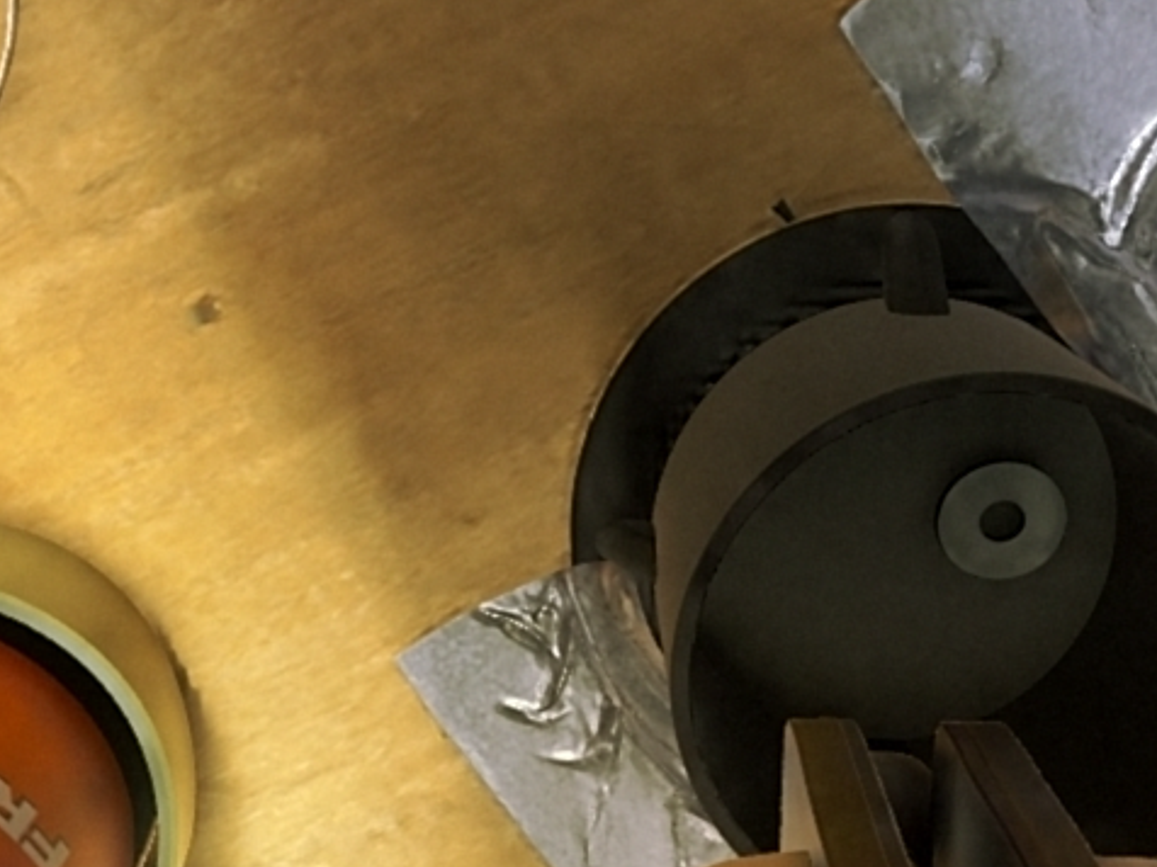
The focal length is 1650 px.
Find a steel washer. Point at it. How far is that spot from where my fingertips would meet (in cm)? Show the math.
Where the fingertips would meet: pixel (882, 810), depth ~ 17.1 cm
Steel washer: pixel (1031, 482), depth ~ 26.4 cm
Ahead = object depth - fingertip depth = 26.4 - 17.1 = 9.3 cm
Right of the fingertips ~ 3.9 cm
Down from the fingertips ~ -4.4 cm
Distance = sqrt(ahead**2 + right**2 + down**2) = sqrt(9.3**2 + 3.9**2 + (-4.4)**2) = 11.0 cm
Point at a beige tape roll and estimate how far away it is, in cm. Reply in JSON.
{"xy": [59, 579], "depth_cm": 26.5}
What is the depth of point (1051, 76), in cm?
24.9
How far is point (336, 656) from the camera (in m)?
0.28
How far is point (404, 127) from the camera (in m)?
0.25
